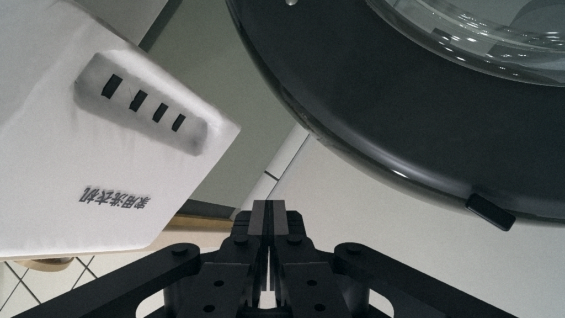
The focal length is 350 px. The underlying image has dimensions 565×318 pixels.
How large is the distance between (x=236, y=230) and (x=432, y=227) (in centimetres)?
68.4

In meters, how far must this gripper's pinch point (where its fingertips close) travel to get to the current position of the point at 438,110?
0.123

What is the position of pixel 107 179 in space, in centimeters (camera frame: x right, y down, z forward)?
(-9.9, 1.2, 19.9)

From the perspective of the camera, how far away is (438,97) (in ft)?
0.673

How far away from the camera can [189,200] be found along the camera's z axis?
0.598m

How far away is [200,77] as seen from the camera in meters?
0.439

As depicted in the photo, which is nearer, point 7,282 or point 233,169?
point 233,169

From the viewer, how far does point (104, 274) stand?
852 mm

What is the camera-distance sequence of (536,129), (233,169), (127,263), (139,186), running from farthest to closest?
(127,263) > (233,169) > (139,186) > (536,129)

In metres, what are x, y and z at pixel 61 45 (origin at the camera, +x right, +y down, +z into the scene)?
(-0.087, -0.045, 0.139)

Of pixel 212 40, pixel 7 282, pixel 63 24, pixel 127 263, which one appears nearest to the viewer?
pixel 63 24

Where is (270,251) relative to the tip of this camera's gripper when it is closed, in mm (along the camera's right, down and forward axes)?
(2, 3, -30)

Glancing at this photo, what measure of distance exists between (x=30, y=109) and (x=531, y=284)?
807 mm

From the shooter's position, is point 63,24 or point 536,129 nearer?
point 63,24

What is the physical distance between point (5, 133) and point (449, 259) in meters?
0.747

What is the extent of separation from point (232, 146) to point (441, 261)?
475mm

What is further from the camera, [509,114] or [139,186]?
[139,186]

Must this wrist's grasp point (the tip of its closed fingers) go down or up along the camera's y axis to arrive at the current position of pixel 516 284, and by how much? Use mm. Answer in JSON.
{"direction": "down", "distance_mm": 207}

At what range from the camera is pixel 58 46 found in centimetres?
13.9

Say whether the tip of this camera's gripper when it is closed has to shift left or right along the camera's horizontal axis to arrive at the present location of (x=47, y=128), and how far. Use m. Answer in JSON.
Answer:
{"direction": "left", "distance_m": 0.095}

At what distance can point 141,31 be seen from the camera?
322 millimetres

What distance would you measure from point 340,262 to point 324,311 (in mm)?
32

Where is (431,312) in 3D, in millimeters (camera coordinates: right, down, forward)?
(35, 36, 83)

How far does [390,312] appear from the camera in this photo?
713mm

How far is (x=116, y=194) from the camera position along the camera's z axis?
0.694 feet

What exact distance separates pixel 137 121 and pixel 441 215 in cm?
68.0

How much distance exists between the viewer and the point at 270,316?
0.081 meters
